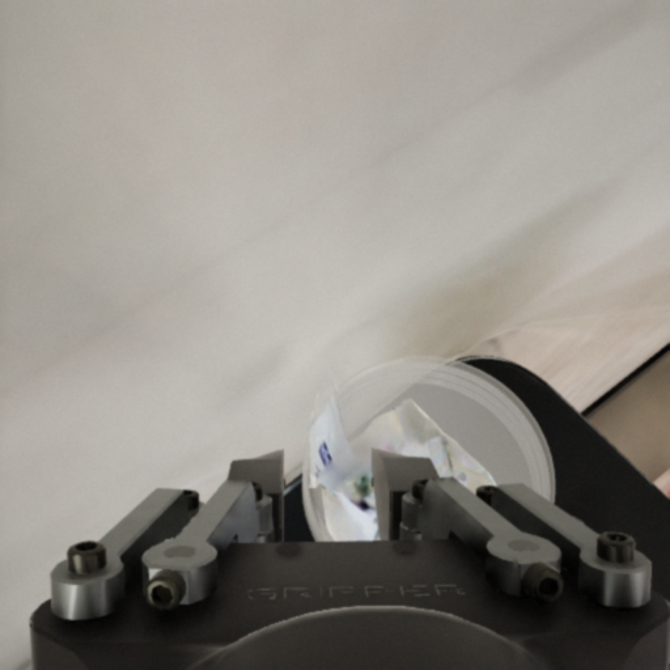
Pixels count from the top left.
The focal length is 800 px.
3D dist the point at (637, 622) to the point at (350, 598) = 1.6 inches.
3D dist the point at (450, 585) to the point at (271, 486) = 2.5 inches.
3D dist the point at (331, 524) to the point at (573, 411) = 8.0 inches.
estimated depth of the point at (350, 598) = 4.7 inches.
